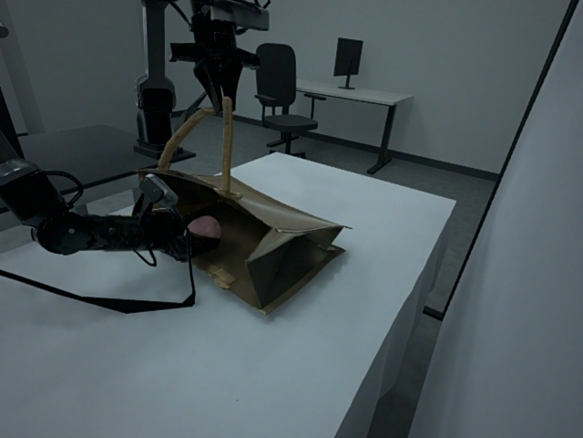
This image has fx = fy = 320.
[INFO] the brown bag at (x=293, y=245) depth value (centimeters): 61.9
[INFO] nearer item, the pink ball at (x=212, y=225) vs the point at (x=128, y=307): point at (x=128, y=307)
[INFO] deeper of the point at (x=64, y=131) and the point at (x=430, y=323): point at (x=430, y=323)
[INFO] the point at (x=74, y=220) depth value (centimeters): 42.8
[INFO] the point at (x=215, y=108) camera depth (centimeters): 49.9
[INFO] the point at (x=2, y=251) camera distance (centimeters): 177.5
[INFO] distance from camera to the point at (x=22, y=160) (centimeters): 40.6
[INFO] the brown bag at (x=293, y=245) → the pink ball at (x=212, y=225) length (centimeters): 15.8
